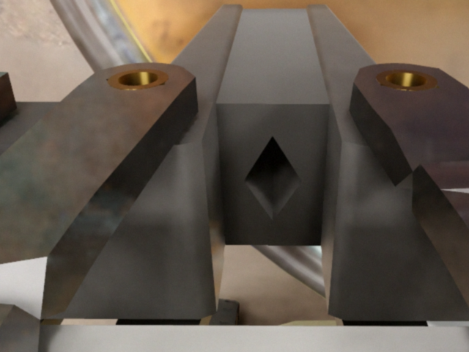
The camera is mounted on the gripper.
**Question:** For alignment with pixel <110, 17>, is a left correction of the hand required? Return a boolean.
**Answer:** true

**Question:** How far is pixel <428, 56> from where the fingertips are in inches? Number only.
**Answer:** 1.5

